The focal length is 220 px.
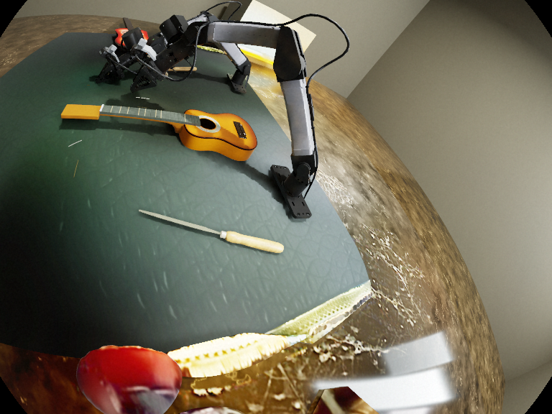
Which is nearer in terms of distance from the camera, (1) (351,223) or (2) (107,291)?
(2) (107,291)

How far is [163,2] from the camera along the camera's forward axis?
112.4cm

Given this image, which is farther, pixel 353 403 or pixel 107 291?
pixel 353 403

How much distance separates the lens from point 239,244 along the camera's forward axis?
0.49m

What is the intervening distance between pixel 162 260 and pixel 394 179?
165.8 cm

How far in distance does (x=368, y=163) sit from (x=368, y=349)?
1.19m

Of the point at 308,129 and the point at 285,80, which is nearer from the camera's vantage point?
the point at 285,80

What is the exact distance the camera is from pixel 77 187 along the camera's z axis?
34.0cm

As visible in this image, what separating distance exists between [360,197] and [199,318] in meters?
0.87

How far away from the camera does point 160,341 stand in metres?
0.29

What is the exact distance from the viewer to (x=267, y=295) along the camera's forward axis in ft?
1.47

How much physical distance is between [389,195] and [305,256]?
3.100 feet

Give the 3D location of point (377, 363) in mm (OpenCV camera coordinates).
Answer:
(284, 437, 472)

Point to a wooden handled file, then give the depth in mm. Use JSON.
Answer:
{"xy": [269, 244], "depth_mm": 507}

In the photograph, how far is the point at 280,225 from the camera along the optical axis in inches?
23.55

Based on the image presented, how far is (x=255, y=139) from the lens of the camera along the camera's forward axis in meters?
0.70

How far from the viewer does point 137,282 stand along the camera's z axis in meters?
0.32

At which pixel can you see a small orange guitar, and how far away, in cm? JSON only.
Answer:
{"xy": [227, 142], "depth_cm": 61.5}

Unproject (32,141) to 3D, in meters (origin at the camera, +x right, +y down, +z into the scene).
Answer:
(-0.614, -0.166, 0.301)
